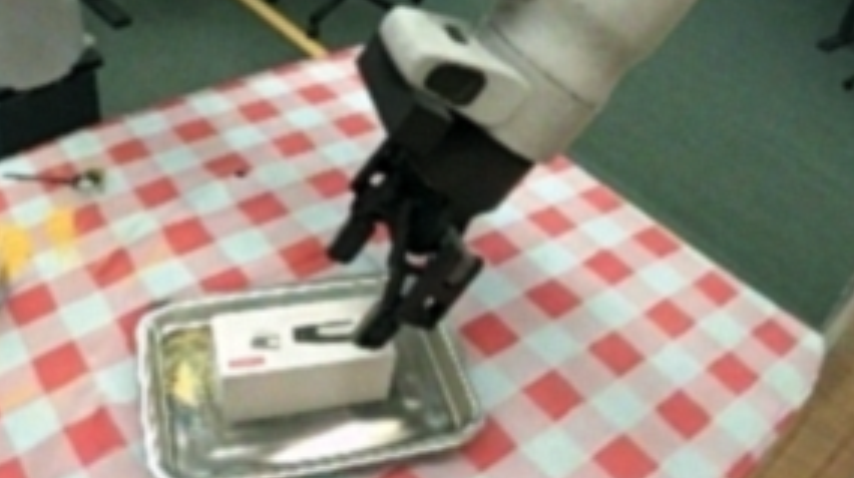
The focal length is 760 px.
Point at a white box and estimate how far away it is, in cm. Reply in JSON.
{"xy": [284, 350], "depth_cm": 51.2}
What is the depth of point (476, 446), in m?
0.557
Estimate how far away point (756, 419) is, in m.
0.623
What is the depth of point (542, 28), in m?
0.384
